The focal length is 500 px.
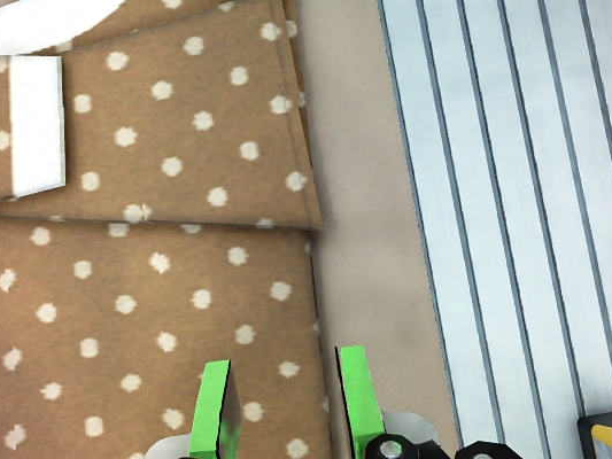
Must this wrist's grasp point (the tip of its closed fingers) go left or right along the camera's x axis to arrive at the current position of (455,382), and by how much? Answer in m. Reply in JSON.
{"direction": "right", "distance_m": 0.114}

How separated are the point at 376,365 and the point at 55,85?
0.194 m

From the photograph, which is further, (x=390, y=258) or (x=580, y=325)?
(x=580, y=325)

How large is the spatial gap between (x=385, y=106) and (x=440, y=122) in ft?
0.518

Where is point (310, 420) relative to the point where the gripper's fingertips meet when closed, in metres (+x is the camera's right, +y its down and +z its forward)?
(0.009, 0.038, 0.068)

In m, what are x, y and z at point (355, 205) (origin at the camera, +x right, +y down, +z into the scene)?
(0.023, -0.011, 0.235)

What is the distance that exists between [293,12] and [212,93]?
56 mm

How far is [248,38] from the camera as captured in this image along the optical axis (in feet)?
0.756

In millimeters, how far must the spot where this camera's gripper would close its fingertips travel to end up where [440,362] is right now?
103

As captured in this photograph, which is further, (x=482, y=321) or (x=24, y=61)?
(x=482, y=321)

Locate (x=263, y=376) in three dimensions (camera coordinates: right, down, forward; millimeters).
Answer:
(-19, 66, 224)

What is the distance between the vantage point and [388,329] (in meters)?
0.232

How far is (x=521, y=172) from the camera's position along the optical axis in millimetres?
376

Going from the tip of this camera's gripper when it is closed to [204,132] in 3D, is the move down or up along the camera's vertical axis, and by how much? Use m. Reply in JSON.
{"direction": "up", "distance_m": 0.092}

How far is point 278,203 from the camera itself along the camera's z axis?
0.225m

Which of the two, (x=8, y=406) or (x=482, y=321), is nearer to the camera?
(x=8, y=406)

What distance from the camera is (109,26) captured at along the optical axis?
0.767ft

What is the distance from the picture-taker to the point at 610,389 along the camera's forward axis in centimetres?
36.8

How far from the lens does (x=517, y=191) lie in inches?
14.77

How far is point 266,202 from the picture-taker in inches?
8.87

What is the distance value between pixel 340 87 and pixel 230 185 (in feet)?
0.233

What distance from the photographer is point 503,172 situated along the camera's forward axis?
0.376 meters

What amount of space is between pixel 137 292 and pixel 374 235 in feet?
0.369

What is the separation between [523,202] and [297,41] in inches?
8.78

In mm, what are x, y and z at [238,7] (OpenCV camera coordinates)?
(-32, -103, 231)
